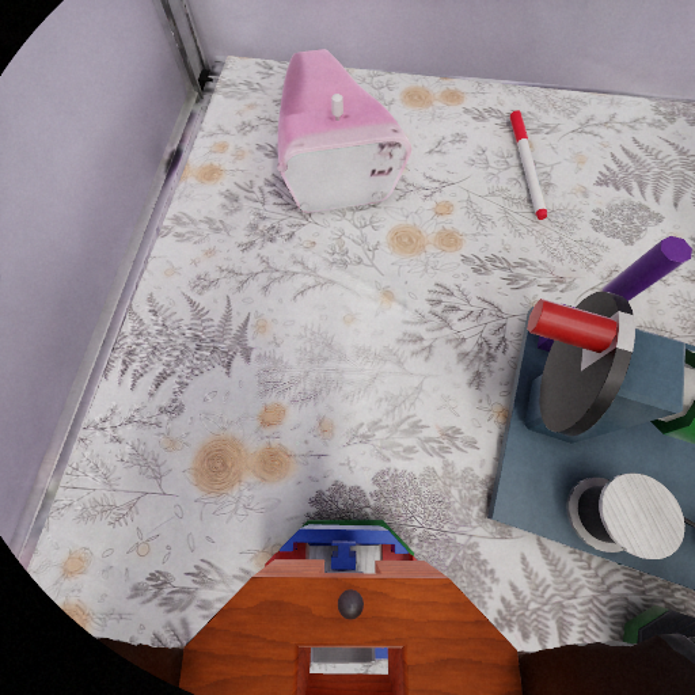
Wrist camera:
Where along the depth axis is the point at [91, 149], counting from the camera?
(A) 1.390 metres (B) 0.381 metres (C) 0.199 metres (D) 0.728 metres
B
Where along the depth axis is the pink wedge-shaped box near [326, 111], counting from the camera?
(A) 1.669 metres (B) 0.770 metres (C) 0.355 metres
C
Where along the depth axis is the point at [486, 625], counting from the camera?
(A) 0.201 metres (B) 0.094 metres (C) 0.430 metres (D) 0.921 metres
B
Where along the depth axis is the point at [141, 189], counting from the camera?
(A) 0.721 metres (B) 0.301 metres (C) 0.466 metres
C
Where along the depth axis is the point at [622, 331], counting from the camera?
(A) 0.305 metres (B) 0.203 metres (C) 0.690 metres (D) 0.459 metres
B
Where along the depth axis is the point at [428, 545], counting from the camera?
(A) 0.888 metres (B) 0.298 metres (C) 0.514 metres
B
